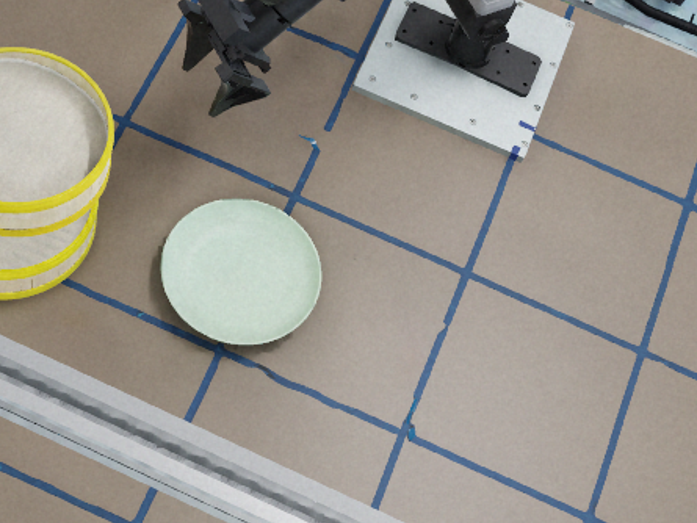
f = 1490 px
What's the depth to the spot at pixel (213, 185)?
Roughly 6.2 feet

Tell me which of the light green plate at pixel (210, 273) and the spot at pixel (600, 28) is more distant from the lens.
The spot at pixel (600, 28)

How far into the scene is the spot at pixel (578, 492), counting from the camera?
Roughly 6.0 feet

